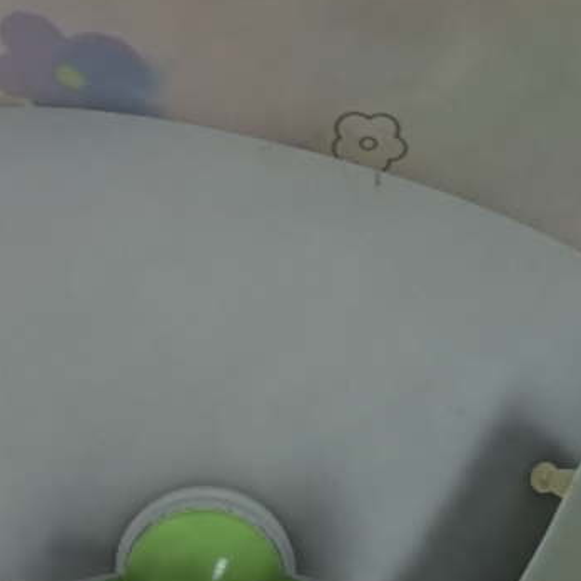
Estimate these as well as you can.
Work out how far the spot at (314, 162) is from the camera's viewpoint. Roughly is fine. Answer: 10 inches
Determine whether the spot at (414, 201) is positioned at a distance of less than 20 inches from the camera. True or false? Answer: true
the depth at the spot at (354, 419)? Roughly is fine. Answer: 8 inches
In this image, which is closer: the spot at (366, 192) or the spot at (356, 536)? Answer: the spot at (356, 536)
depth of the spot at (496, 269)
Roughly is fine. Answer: 10 inches
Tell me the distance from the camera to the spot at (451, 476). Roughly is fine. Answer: 8 inches
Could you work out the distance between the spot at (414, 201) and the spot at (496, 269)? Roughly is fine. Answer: 3 inches
